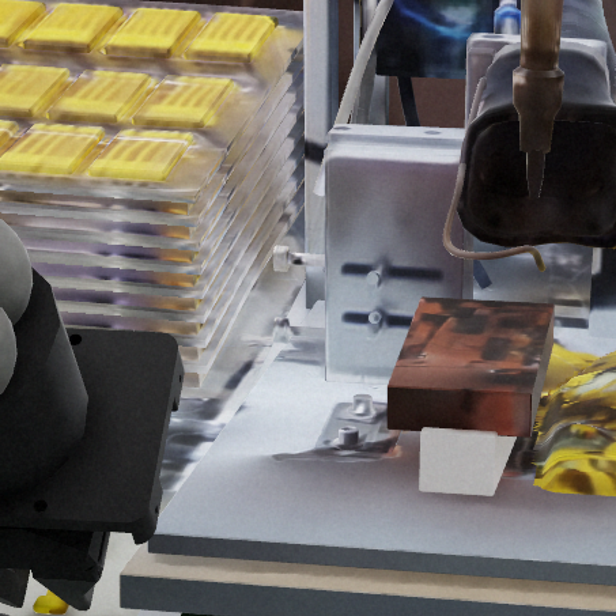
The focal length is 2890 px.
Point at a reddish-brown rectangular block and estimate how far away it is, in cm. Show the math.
Location: (441, 354)
Edges: (395, 362), (546, 370)
Apparent size = sqrt((546 - 395)^2 + (370 - 362)^2) = 151 px
True size ≈ 5.3 cm
Distance = focal length * true size / apparent size = 2890 * 5.3 / 151 = 101.4 cm
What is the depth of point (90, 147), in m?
1.12
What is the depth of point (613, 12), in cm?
189.8
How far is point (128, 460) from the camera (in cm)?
82.6
